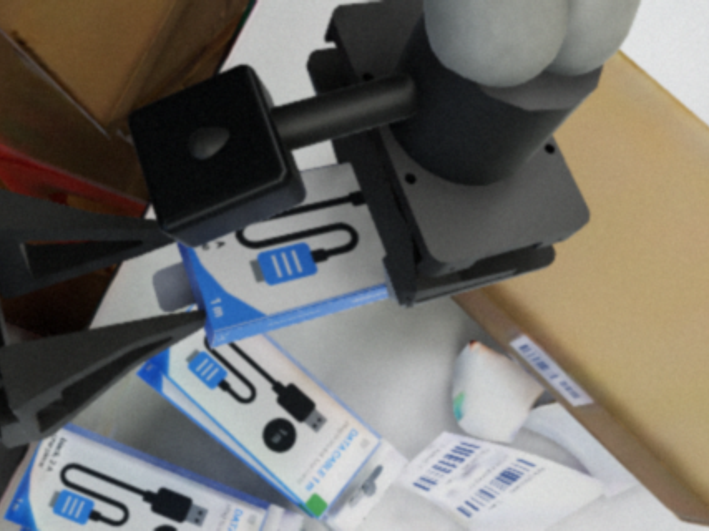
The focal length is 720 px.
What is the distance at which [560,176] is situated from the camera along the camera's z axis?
254mm

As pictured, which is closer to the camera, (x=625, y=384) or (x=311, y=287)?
(x=311, y=287)

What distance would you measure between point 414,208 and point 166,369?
0.937 ft

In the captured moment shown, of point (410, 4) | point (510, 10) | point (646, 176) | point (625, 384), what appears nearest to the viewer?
point (510, 10)

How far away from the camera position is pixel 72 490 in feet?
1.54

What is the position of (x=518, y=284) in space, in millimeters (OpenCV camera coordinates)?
(106, 12, 464)

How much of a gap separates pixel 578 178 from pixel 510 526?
269mm

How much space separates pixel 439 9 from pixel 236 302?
14.9 cm

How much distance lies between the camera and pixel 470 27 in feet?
0.61

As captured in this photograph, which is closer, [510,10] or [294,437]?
[510,10]

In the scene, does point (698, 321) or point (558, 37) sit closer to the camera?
point (558, 37)

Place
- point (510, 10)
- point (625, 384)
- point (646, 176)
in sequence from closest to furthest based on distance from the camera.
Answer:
point (510, 10) < point (625, 384) < point (646, 176)

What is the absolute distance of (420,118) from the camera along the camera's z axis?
224 mm

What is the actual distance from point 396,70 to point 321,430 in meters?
0.28

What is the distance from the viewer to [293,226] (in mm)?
312

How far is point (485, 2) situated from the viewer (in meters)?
0.18

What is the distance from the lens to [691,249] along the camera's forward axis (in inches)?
18.63

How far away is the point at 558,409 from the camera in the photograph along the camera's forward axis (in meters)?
0.56

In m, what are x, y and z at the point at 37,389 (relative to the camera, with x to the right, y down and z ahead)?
(-0.104, 0.041, 0.241)

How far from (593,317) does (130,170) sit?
0.62m

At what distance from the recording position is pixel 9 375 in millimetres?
238

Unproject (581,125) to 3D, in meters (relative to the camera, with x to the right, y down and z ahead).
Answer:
(0.157, -0.097, 0.495)
